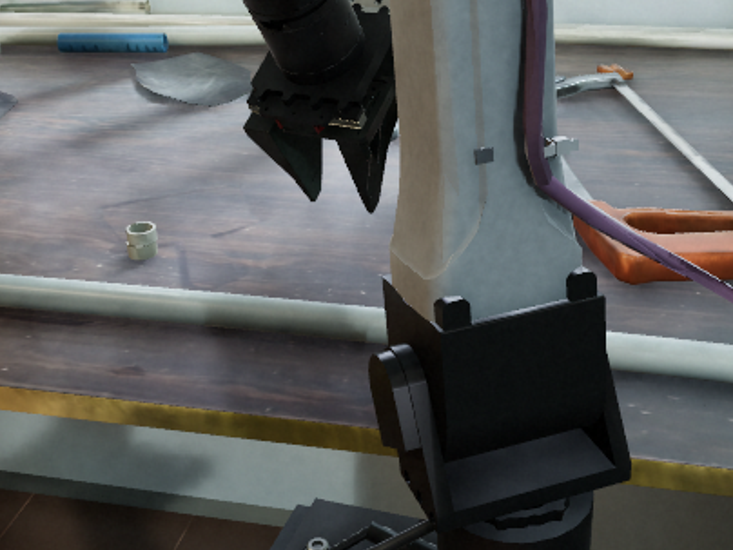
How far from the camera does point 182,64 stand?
1228 mm

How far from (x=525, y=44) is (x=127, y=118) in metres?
0.761

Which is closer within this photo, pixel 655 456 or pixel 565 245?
pixel 565 245

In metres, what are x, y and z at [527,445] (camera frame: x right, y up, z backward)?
(0.064, -0.068, -0.466)

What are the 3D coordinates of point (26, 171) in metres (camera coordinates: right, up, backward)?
(-0.291, 0.088, -0.992)

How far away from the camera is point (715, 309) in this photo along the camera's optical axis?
739 millimetres

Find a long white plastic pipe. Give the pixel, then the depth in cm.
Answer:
[113,304], 75.1 cm

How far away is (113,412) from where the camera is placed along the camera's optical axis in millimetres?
688

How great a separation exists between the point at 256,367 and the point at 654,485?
24.2cm

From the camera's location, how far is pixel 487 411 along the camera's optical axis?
428 mm

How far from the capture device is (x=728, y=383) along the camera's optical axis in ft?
2.186

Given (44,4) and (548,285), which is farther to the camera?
(44,4)

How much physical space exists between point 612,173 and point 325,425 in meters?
0.393

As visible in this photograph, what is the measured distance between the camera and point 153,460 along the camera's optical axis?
1.680 meters

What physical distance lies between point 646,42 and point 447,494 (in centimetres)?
87.0

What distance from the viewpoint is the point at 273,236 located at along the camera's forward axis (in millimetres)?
860

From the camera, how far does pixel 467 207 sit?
0.405 m

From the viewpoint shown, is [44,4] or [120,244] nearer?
[120,244]
